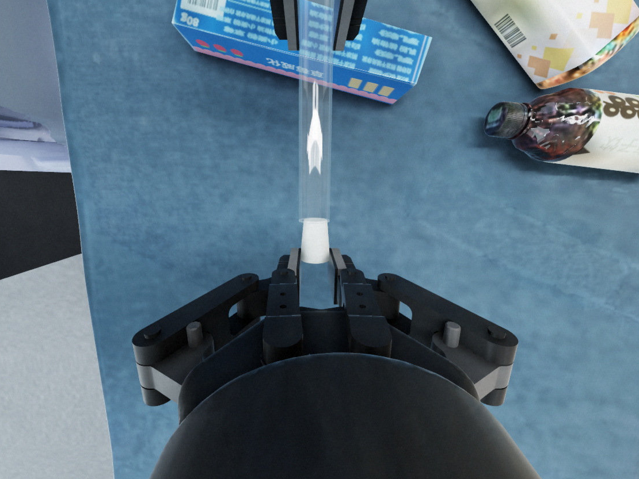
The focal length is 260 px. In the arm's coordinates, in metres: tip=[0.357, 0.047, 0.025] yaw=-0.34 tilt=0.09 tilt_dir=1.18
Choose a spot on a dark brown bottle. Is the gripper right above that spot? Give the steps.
Dark brown bottle: pixel (564, 122)
Spot straight below the gripper: (310, 231)
Gap right in the picture ~ 0.213 m
Gap up in the picture ~ 0.104 m
Picture right, in the arm's axes = (cos(yaw), sin(yaw)) = (cos(-0.34), sin(-0.34)) = (0.943, -0.333)
Picture up, in the arm's axes = (-sin(yaw), cos(yaw)) = (0.333, 0.943)
Move = gap right * picture right + gap up * picture up = 0.213 * (0.943, -0.333) + 0.104 * (0.333, 0.943) = (0.235, 0.027) m
Target = tip + move = (0.357, 0.047) + (0.235, 0.027) = (0.592, 0.074) m
Length of the move = sqrt(0.235**2 + 0.027**2) = 0.237 m
Lined up (within 0.02 m)? 0.237 >= 0.02, so no
